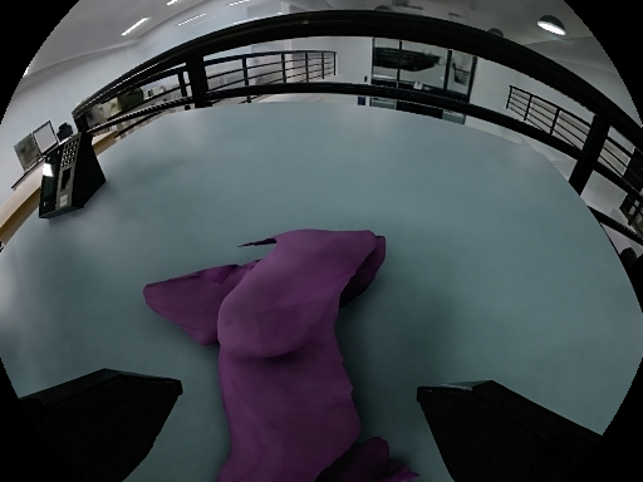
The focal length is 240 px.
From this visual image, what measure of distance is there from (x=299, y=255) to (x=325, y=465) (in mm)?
98

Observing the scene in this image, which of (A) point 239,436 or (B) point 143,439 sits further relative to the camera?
(A) point 239,436

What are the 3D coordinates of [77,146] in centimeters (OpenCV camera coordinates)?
(-40.0, -15.5, 21.2)

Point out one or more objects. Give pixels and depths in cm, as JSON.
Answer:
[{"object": "purple cloth", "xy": [256, 313], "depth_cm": 9.4}]

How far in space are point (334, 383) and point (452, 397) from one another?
0.181 feet

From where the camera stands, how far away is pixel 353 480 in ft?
0.208

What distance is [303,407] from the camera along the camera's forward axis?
0.083m

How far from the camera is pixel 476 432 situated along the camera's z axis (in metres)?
0.029

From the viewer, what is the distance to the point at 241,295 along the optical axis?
0.098 m

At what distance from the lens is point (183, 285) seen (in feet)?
0.396

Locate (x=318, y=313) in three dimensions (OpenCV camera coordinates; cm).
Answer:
(-0.1, 3.0, 9.6)

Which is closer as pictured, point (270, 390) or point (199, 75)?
point (270, 390)

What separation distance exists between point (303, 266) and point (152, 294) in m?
0.095

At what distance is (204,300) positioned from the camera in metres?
0.123

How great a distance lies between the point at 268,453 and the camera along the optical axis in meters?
0.071

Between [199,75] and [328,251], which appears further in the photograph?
[199,75]

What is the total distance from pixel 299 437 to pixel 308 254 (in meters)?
0.085

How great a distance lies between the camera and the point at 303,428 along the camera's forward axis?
7.7cm
